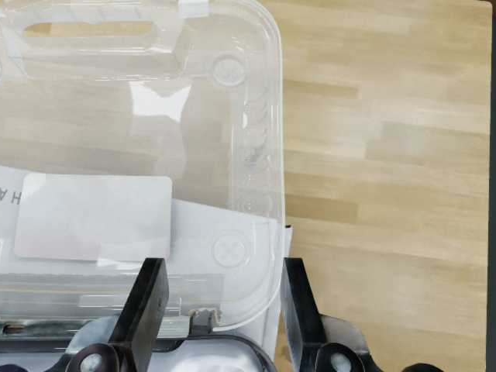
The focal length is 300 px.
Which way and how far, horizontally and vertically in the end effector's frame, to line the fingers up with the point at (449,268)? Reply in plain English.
To line the gripper up with the point at (449,268) in its own frame, it should move 25.3 cm to the right and 15.6 cm down.

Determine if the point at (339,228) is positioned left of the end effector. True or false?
False.

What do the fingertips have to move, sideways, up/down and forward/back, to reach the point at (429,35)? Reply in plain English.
25.4 cm to the right, 8.7 cm up and 33.9 cm forward to reach the point at (429,35).

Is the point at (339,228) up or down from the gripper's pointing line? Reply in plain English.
To aim directly at the point at (339,228), the end effector must shift, in its own frame, down.

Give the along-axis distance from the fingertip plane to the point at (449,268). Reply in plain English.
Looks like 17.2 cm.

